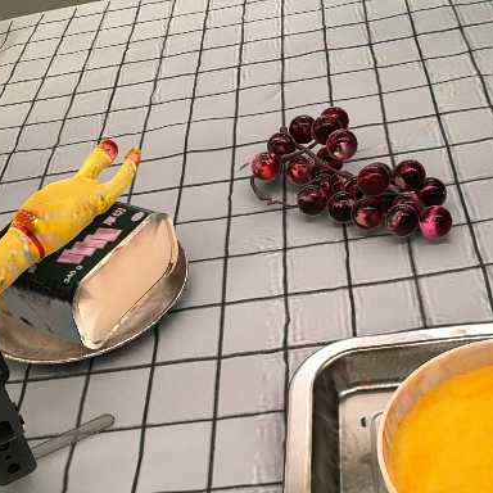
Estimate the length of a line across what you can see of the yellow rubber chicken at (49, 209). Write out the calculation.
Actual size ≈ 3.4 cm
Edge pixels: (37, 192), (71, 238)
Apparent size = √((71 − 37)² + (238 − 192)²) = 57 px
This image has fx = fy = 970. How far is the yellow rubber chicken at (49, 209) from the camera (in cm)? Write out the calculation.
Depth = focal length × actual size / apparent size = 970 × 3.4 / 57 = 57.9 cm
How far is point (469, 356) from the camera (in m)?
0.426
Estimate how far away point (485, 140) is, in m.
0.665
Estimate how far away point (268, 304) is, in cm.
57.2
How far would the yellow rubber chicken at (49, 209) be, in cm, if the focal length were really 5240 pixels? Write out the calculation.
Depth = focal length × actual size / apparent size = 5240 × 3.4 / 57 = 312.6 cm
